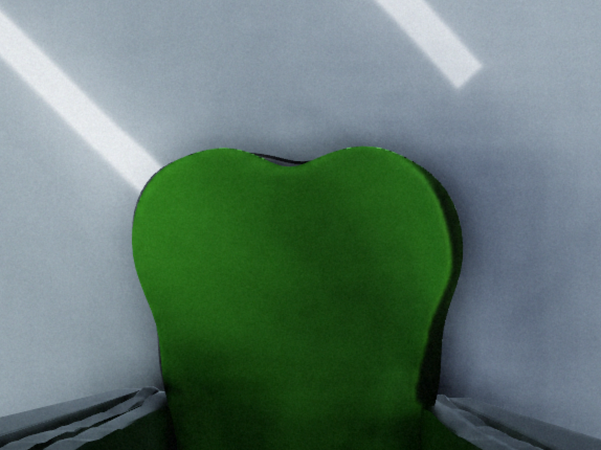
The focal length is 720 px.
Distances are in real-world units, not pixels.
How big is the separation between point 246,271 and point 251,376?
0.013 m

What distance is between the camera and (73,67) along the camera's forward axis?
0.101 m

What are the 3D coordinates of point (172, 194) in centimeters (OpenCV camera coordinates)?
(-1.5, -0.4, 8.5)

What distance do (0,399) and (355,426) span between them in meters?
0.055

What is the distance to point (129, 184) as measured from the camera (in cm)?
10.3

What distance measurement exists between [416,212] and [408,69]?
0.025 m

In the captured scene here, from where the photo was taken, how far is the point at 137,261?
8.6 cm

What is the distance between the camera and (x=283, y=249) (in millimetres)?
85

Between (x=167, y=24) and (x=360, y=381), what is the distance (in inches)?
2.14

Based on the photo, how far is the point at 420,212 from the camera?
8.4 centimetres

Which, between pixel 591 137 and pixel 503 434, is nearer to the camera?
pixel 503 434

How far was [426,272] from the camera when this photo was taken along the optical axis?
0.085 metres

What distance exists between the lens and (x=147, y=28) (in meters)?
0.100

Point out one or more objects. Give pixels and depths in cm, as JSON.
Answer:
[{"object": "green whiteboard eraser", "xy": [289, 316], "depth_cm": 8.7}]

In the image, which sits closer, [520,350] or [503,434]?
[503,434]

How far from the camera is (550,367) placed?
0.103 metres

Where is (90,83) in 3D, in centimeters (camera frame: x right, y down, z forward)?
(-2.9, -2.0, 10.1)

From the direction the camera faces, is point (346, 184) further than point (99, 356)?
No
